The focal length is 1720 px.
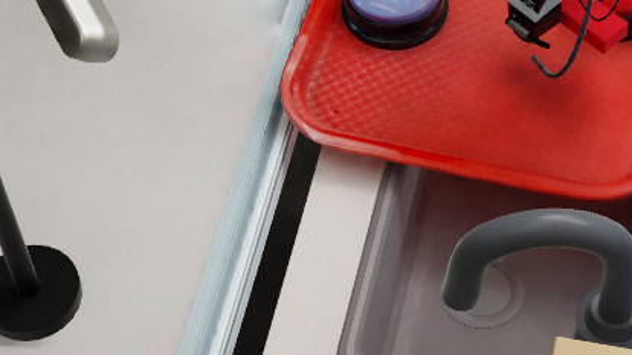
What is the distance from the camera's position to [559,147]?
48.21 inches

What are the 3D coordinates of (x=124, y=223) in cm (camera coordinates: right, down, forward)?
(-13.6, 3.2, 122.7)

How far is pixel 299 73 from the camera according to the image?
1.258m

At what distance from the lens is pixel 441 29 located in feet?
4.245

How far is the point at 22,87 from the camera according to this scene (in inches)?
51.22

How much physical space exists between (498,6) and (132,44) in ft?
0.926

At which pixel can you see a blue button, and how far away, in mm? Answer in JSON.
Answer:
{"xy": [417, 6], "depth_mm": 1266}

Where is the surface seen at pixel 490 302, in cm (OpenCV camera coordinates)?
(12.6, 9.0, 124.5)

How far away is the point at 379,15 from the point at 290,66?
0.076 meters

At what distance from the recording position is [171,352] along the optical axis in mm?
1166

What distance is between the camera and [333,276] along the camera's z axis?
1.195m

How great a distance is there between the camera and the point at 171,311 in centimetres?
118.4

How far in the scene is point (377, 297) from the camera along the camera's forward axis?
1.199 metres
